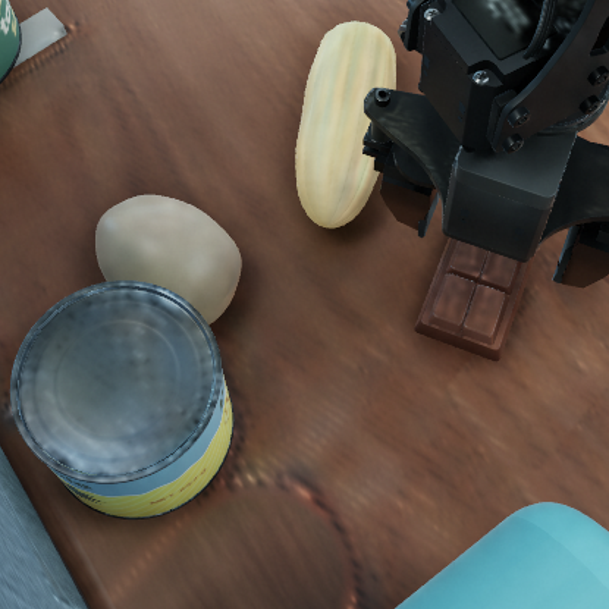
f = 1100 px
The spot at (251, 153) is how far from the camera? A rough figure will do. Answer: 0.44 meters
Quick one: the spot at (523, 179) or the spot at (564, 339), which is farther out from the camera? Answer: The spot at (564, 339)
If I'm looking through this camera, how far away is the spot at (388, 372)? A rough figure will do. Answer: 0.40 meters
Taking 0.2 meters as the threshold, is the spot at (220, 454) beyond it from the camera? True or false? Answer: True
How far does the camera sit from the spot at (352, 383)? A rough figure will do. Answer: 0.40 meters
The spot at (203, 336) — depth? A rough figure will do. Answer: 0.36 meters
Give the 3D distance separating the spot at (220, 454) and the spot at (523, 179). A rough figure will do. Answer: 0.15 meters
